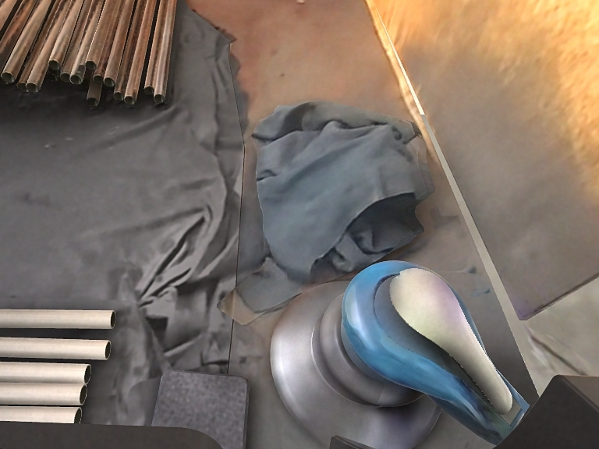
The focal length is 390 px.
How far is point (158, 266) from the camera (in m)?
0.32
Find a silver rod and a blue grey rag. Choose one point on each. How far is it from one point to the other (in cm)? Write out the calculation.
Silver rod: at (35, 397), depth ≈ 24.4 cm
Blue grey rag: at (364, 178), depth ≈ 32.9 cm
Difference across the image ≈ 27.2 cm
Depth difference = 32.9 - 24.4 = 8.5 cm
Distance = √(difference across the image² + depth difference²) = √(27.2² + 8.5²) = 28.5 cm
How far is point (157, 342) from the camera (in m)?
0.28
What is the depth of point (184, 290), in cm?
30.8
